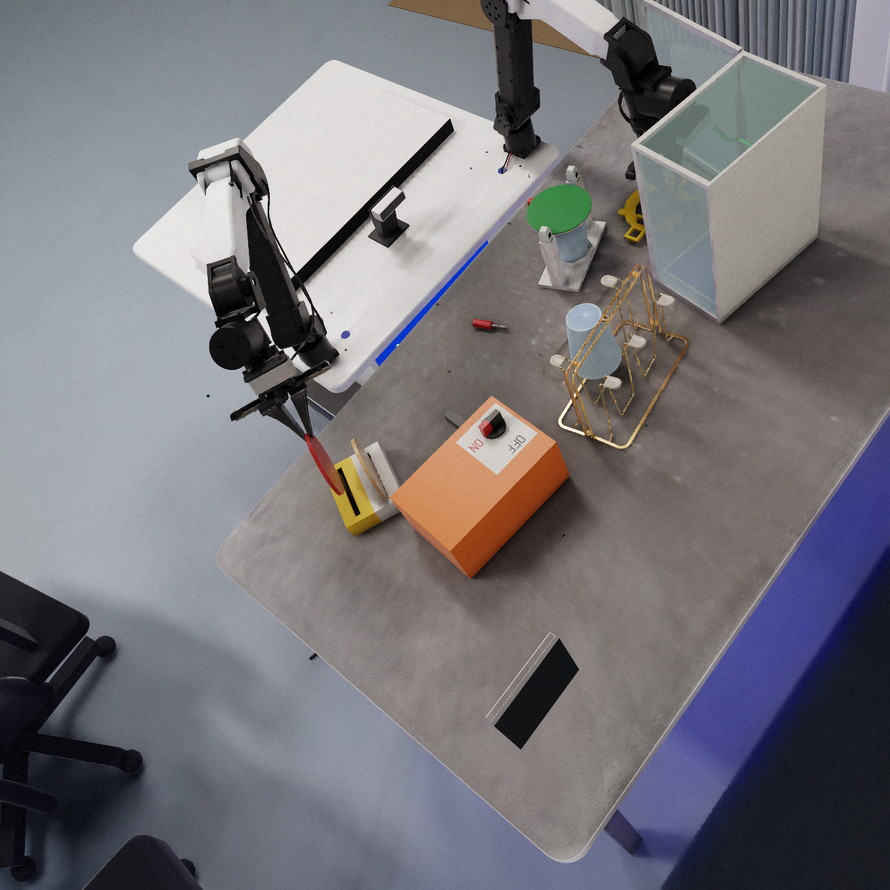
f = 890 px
The width of the dryer at [475, 524] is 0.23 meters.
From where the picture was taken, the gold wire cup rack at [637, 341] is about 1.31 meters away.
The dryer at [475, 524] lies at a distance from the gold wire cup rack at [637, 341] of about 0.36 meters.
Of the dryer at [475, 524] and the chair at [27, 706], the one nearer the lens is the dryer.
